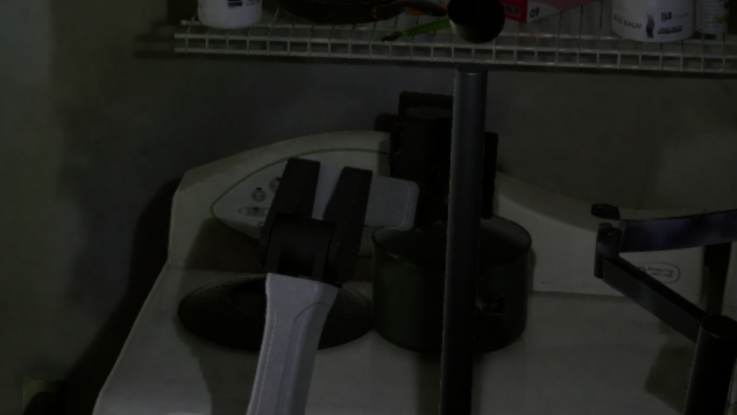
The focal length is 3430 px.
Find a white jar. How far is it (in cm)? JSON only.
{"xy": [672, 22], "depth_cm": 419.4}
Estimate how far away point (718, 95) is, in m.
4.528
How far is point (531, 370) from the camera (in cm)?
402.4
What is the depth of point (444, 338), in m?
3.244
